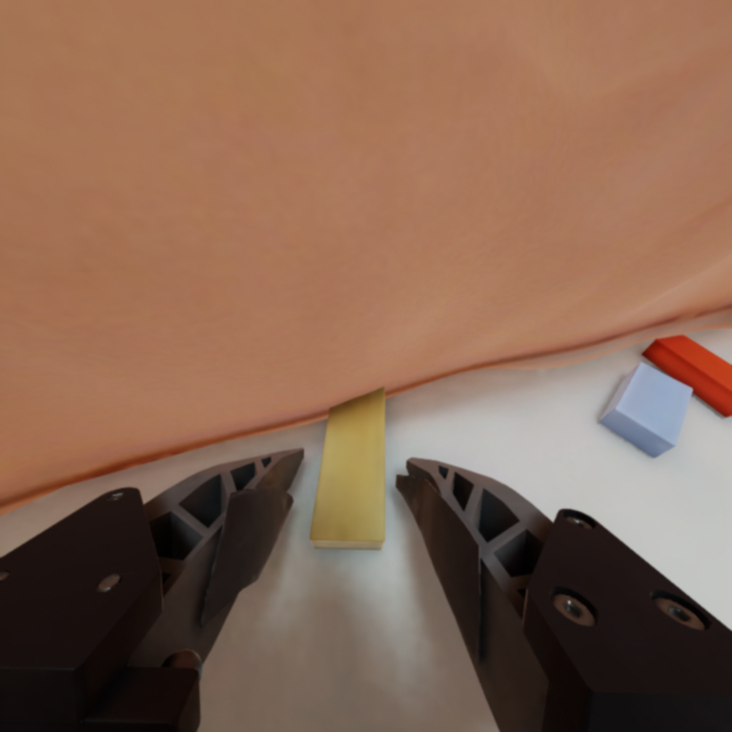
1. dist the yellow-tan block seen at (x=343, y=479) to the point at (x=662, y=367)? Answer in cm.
23.4 cm
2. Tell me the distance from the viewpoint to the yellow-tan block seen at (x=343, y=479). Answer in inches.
4.5 in
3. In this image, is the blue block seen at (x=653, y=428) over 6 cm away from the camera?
yes
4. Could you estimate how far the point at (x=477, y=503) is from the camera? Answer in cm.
7.3 cm
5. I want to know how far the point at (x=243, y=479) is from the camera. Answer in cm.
9.0 cm
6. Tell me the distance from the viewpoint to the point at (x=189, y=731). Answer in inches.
1.3 in
